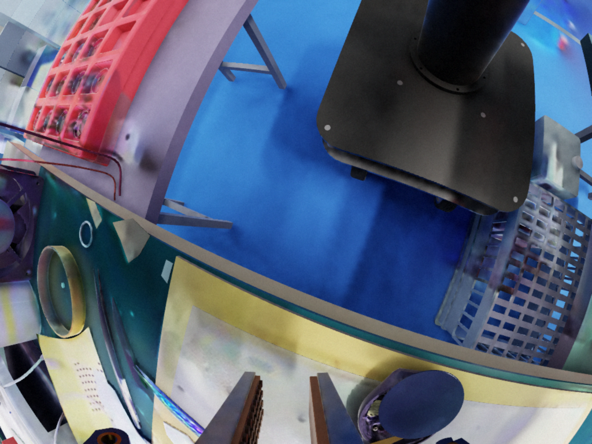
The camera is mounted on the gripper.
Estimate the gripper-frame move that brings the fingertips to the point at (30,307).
Left: 11.6 in / down: 0.6 in / forward: 3.5 in.
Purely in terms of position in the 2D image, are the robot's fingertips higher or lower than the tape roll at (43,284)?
Lower.
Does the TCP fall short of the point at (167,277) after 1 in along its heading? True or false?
True.
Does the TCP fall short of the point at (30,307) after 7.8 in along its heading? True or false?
False.
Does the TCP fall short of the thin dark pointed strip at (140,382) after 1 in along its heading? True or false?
True.
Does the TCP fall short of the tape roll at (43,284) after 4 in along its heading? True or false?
False.
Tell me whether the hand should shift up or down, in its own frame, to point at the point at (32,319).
Down.
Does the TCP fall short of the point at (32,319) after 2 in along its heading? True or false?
True.
